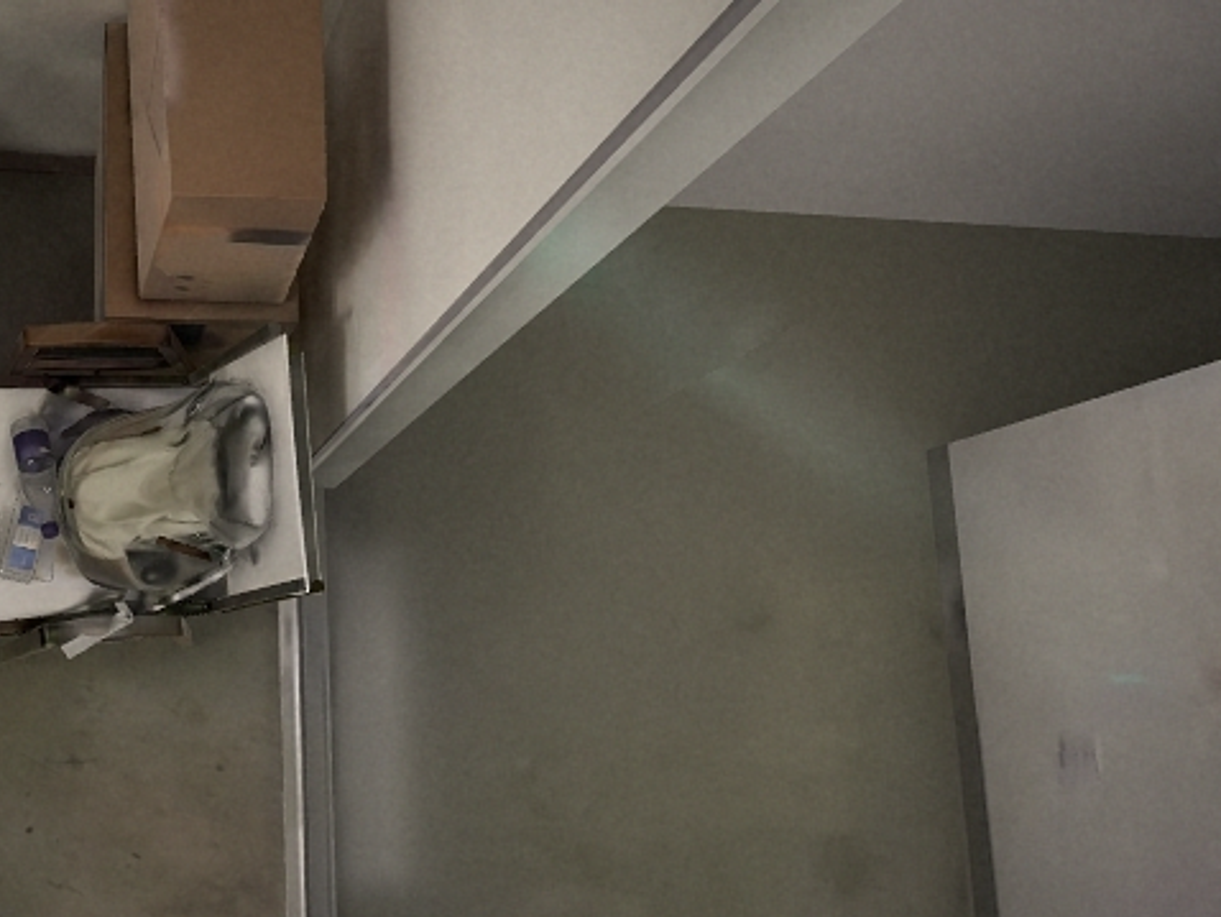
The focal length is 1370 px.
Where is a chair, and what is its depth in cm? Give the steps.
Pixel: (98, 341)
Edges: (13, 348), (183, 348)
Size in pixels = 183 - 13 = 170 px
Real size: about 29.4 cm
Distance from the camera = focal length * real size / size in pixels = 1370 * 29.4 / 170 = 236.9 cm
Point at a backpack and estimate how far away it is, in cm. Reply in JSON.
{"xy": [195, 453], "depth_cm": 230.9}
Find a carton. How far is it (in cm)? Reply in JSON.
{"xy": [213, 141], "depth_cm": 189.4}
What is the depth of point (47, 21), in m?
2.488
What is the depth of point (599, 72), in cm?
125.4
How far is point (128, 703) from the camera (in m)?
3.006
